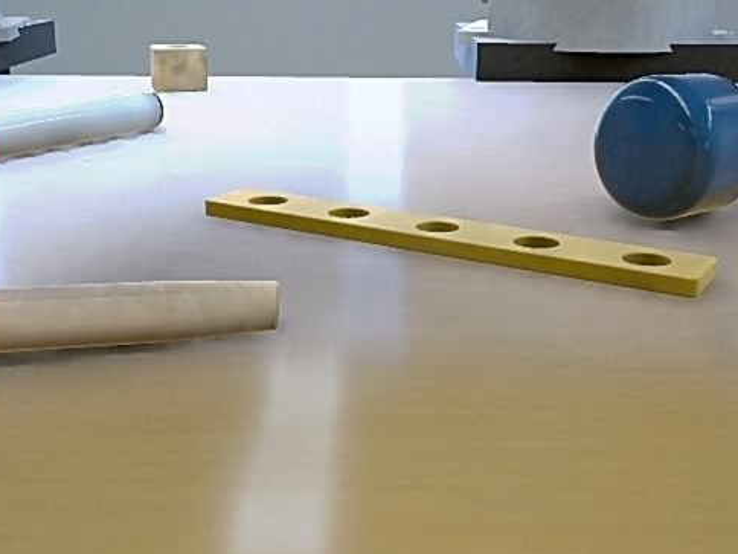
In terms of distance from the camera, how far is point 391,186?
1.223ft

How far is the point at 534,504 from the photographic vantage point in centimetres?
15.9

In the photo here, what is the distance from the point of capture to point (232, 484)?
16.4 cm

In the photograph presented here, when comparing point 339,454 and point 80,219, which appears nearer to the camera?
point 339,454

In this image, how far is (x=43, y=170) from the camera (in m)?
0.396

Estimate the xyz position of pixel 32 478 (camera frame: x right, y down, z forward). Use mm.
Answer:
(-53, 32, 165)

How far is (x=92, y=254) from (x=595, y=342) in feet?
0.458

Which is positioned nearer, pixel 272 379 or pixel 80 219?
pixel 272 379

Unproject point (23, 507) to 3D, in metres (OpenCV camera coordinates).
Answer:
(-0.051, 0.034, 0.156)

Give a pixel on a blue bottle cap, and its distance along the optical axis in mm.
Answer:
(676, 154), 307 mm

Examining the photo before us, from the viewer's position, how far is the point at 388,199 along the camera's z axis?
13.95 inches

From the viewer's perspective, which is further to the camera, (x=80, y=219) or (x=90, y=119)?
(x=90, y=119)

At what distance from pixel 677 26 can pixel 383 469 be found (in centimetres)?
57.4

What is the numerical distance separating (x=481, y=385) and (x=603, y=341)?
1.49 inches

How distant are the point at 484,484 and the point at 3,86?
55.4cm

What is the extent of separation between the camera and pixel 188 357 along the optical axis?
0.214m

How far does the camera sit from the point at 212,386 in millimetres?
200

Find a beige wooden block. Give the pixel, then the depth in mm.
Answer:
(183, 74), 616 mm

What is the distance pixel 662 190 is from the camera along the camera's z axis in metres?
0.313
